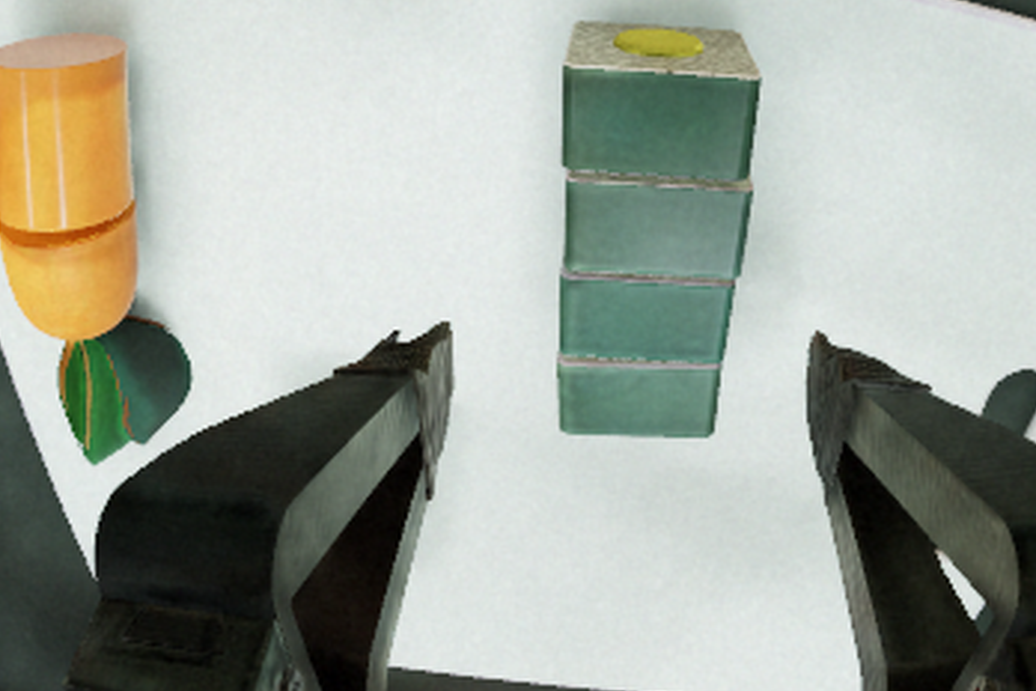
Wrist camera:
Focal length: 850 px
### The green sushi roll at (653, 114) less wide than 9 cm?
yep

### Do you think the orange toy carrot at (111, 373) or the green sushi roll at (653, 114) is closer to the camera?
the green sushi roll

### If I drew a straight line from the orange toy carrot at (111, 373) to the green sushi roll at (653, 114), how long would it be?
about 16.8 cm

